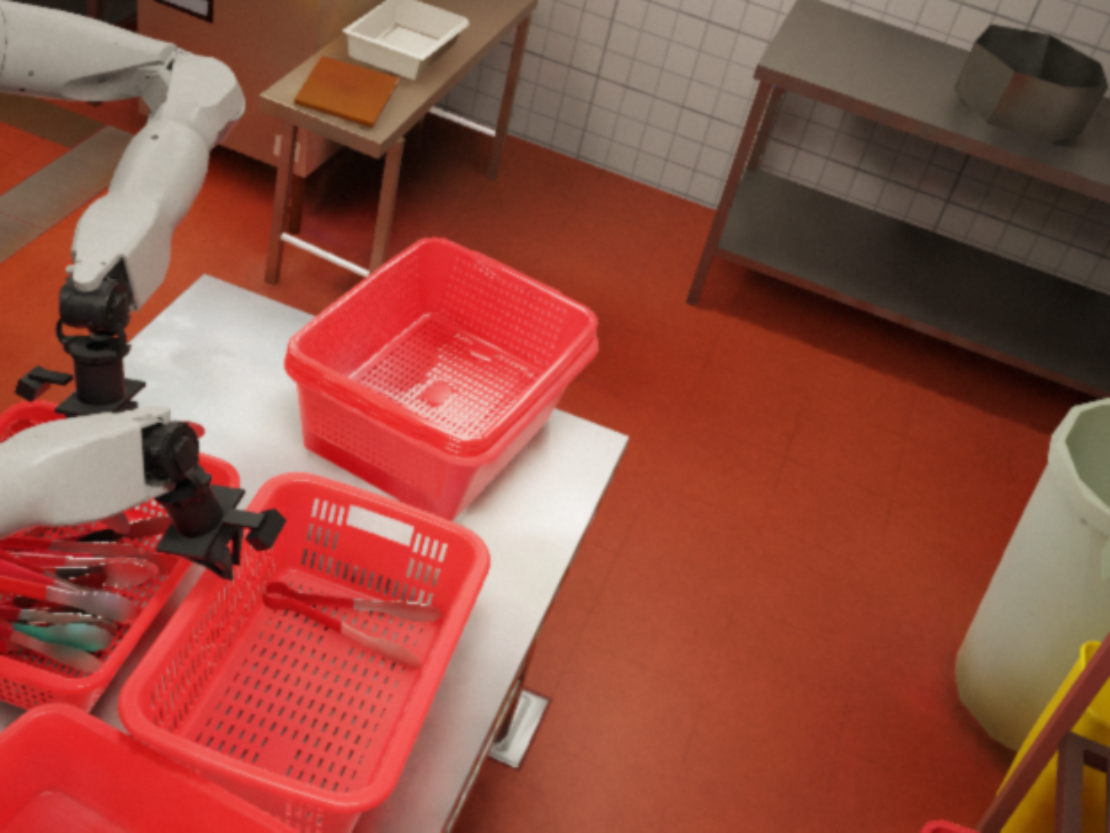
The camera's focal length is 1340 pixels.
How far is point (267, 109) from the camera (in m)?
3.289
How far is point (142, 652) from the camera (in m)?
1.710
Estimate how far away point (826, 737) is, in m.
2.890
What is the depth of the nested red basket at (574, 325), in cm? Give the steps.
True size ≈ 34.0 cm
Opposite edges: (351, 288), (541, 388)
Apparent size = √((541 - 351)² + (388 - 288)²) = 215 px
Distance from the camera = focal length · true size / apparent size = 1340 · 34.0 / 215 = 211.9 cm
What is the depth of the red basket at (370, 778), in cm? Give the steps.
True size ≈ 32.4 cm
Opposite edges: (200, 576), (429, 706)
Apparent size = √((429 - 200)² + (706 - 576)²) = 263 px
Distance from the camera = focal length · true size / apparent size = 1340 · 32.4 / 263 = 165.1 cm
